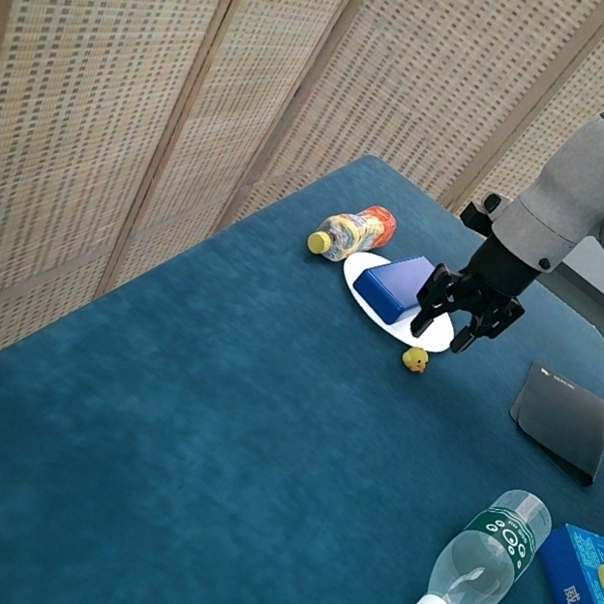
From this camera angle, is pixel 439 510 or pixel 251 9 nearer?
pixel 439 510

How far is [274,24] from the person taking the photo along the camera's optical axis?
1.16m

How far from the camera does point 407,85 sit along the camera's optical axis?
142.6cm

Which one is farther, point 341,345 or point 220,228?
point 220,228

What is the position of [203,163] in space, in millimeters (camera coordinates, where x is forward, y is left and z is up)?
(1341, 227, 321)

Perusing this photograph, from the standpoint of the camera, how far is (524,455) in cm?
79.9

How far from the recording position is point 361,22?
4.554 feet

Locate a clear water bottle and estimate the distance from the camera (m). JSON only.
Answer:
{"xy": [480, 550], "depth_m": 0.529}

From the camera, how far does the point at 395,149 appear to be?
1.51 metres

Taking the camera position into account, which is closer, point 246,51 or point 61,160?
point 61,160

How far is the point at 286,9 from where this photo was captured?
1.16 m

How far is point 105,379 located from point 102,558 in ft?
0.53

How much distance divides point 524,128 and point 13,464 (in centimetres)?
135.1

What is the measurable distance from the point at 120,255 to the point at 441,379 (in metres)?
0.79

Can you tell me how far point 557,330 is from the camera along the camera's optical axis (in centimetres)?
120.4

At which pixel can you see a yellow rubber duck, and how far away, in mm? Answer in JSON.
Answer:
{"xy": [410, 359], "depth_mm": 789}

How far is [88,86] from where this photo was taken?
798 millimetres

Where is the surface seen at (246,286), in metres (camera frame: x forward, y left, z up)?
(0.735, 0.070, 0.020)

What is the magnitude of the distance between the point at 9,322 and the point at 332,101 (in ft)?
3.06

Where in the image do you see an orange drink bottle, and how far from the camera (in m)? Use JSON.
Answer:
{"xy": [361, 234], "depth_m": 0.889}
